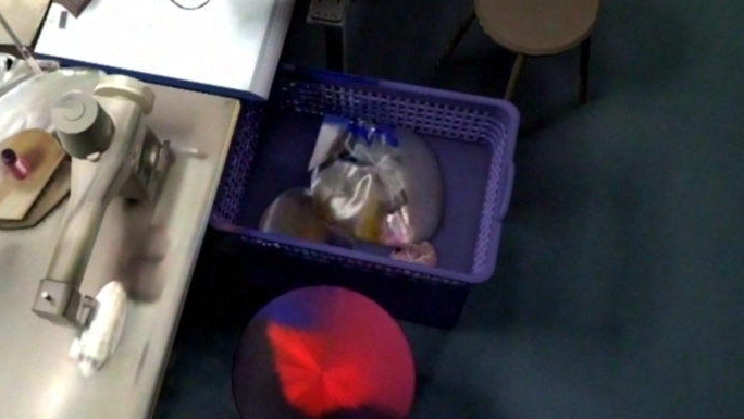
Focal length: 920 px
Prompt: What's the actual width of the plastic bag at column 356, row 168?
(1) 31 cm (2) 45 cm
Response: 1

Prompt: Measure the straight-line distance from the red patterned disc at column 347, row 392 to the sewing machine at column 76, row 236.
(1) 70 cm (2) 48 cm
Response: 1

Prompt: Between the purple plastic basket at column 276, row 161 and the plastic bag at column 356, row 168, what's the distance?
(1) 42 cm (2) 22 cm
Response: 2

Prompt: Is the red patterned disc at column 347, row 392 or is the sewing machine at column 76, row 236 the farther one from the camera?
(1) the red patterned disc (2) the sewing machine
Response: 1

